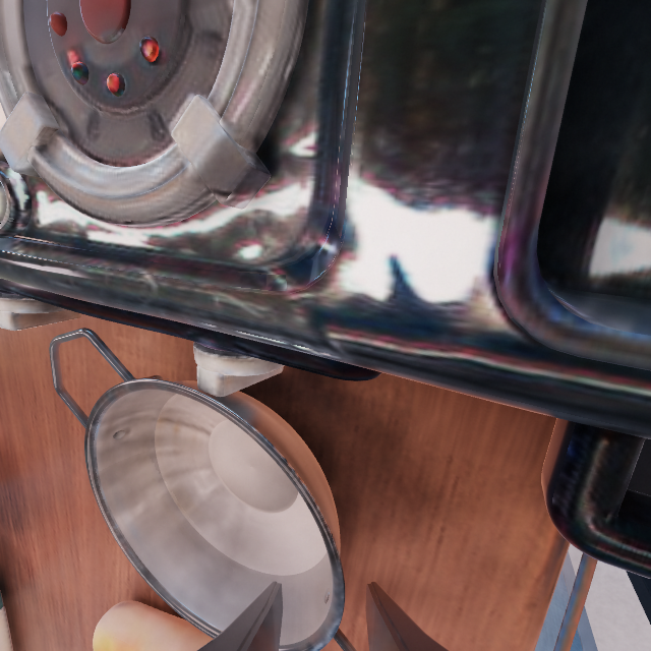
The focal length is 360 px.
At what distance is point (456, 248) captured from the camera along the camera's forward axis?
0.175 ft

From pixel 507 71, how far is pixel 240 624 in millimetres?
104

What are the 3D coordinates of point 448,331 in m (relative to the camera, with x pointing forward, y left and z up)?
(0.056, -0.019, -0.001)

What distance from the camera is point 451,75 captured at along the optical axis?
0.049m

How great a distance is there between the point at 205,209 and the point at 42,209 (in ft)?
0.178

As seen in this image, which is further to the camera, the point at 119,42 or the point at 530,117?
the point at 119,42

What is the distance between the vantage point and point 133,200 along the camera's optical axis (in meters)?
0.072

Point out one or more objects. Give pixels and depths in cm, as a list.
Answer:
- silver metal pot (231,502): 14.4 cm

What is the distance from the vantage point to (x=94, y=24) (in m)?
0.068

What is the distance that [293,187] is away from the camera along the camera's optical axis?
66mm

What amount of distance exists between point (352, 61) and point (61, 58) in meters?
0.063

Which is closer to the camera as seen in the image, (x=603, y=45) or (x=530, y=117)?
(x=530, y=117)

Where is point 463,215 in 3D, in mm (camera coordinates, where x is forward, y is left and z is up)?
(52, -20, 16)

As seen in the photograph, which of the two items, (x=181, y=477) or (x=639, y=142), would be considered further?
(x=181, y=477)

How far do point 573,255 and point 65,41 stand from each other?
113 millimetres

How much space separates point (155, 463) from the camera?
141mm

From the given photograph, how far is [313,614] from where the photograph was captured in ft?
0.354

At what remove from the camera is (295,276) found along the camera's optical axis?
6.7 centimetres
